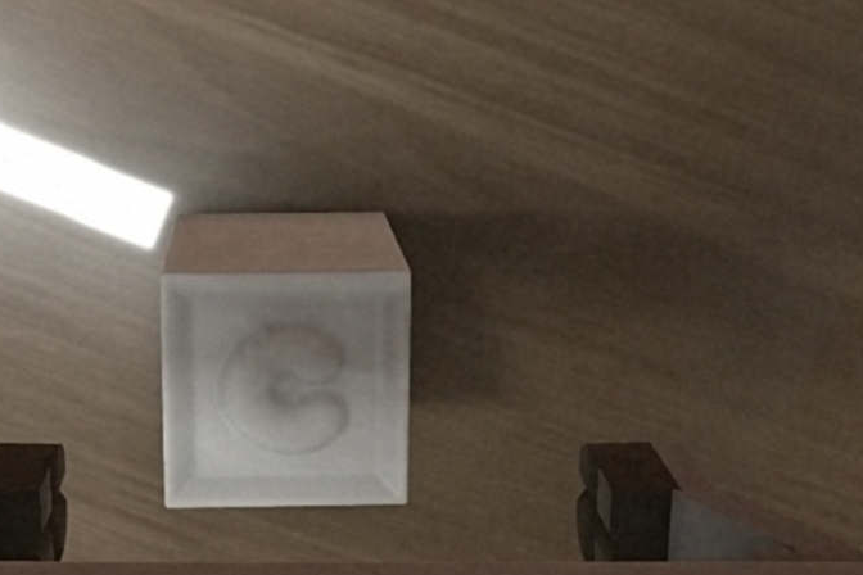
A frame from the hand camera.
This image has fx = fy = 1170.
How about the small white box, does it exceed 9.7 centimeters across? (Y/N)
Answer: N.
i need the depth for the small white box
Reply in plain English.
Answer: The small white box appears at a camera distance of 24.0 centimeters.
